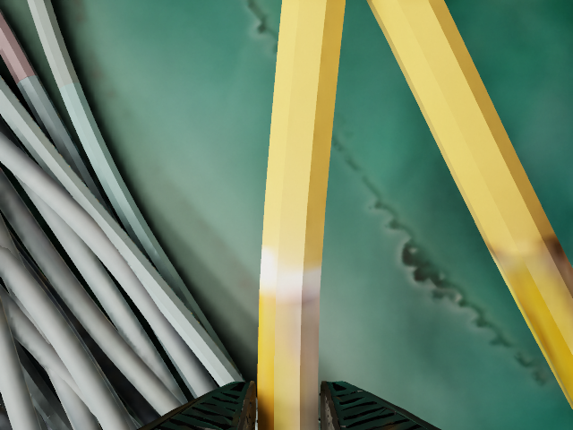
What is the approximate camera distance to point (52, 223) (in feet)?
0.582

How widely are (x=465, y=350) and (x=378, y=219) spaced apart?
1.88 inches

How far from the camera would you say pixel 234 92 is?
18.2 cm

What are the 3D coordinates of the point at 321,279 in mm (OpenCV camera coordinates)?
(11, 20, 185)

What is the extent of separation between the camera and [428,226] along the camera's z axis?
0.595ft

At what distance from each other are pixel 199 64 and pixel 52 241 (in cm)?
7.1

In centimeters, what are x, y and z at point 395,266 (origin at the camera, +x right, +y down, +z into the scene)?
(3.3, 1.6, 18.3)

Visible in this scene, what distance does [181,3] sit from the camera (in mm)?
182

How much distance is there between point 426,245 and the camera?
0.182 m

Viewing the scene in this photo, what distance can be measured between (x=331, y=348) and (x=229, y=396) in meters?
0.066

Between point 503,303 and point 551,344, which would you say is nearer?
point 551,344

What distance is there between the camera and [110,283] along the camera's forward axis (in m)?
0.179

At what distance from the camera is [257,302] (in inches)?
7.34

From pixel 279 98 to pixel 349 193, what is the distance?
0.063m

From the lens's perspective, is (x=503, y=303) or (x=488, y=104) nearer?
(x=488, y=104)

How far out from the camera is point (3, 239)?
17.0 cm

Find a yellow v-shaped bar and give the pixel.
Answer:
[288, 157]
